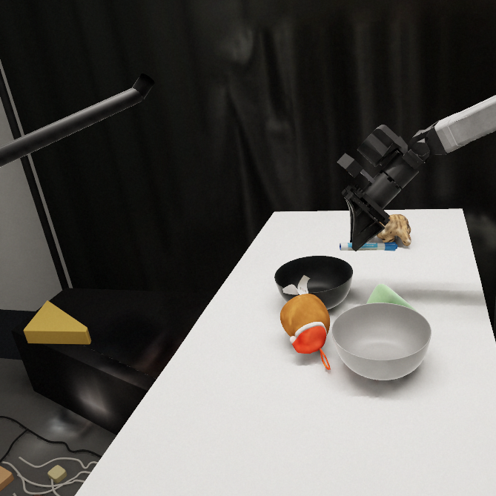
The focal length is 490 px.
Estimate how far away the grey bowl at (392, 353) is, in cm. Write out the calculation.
Real span: about 16.6 cm
Edges: (333, 341), (429, 341)
Apparent span = 429 - 333 = 96 px
Distance = focal length * real span / apparent span = 490 * 16.6 / 96 = 84.7 cm
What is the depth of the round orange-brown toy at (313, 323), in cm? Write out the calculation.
Real span: about 8.4 cm
Edges: (289, 335), (329, 316)
Apparent span = sqrt((329 - 289)^2 + (335 - 316)^2) = 44 px
Distance = focal length * real span / apparent span = 490 * 8.4 / 44 = 93.5 cm
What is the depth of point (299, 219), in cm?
156.3
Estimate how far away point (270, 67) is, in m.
1.67
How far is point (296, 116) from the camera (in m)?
1.71
